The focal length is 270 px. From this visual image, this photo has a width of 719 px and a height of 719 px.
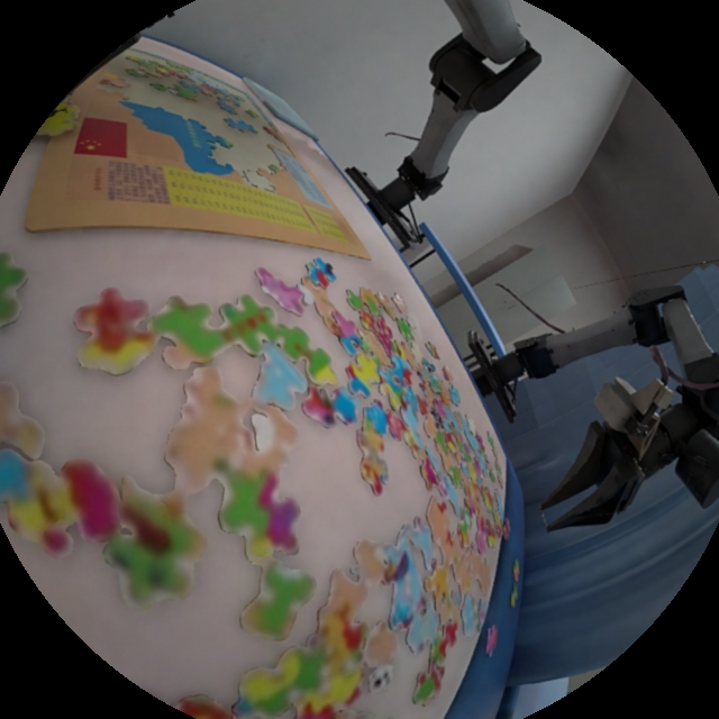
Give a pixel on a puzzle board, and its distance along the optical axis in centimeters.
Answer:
(201, 161), 12.8 centimeters

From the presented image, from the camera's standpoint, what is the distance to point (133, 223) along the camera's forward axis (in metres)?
0.076

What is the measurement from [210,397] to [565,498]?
0.360 meters

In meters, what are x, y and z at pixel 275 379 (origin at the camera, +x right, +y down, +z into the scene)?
(-0.035, 0.008, 0.110)

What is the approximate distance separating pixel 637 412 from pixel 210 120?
0.458 metres

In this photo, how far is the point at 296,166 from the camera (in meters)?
0.260

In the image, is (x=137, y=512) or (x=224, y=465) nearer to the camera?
(x=137, y=512)

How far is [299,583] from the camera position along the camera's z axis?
7.0cm

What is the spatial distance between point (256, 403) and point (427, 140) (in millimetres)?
468

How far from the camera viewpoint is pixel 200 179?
0.121 meters

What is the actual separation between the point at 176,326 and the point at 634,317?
597 millimetres

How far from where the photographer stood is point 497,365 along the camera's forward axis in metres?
0.552

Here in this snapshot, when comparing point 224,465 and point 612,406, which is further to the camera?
point 612,406

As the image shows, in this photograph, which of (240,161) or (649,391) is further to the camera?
(240,161)

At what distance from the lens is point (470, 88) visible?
0.187 metres

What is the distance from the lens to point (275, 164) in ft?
0.728

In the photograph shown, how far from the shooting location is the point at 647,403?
12.1 cm

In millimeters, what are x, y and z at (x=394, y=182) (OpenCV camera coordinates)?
(73, -365, 477)
